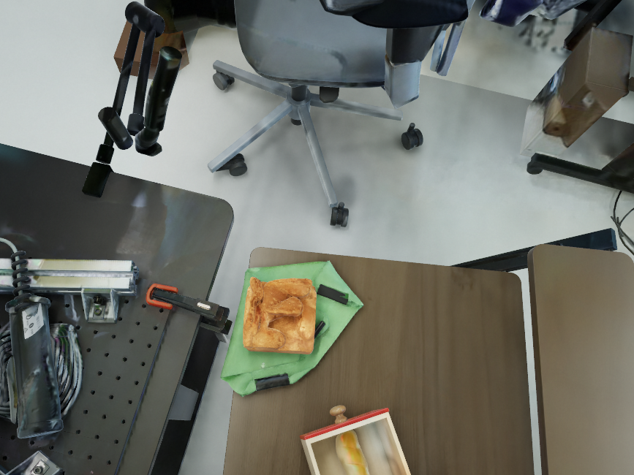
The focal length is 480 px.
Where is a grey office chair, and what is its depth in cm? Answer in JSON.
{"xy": [333, 36], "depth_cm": 116.1}
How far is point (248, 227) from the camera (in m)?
1.571
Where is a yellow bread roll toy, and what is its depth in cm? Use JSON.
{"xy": [352, 468], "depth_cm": 65.5}
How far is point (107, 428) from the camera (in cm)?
62.2
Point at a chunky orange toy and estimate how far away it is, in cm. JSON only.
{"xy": [281, 330], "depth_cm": 70.2}
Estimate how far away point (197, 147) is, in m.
1.657
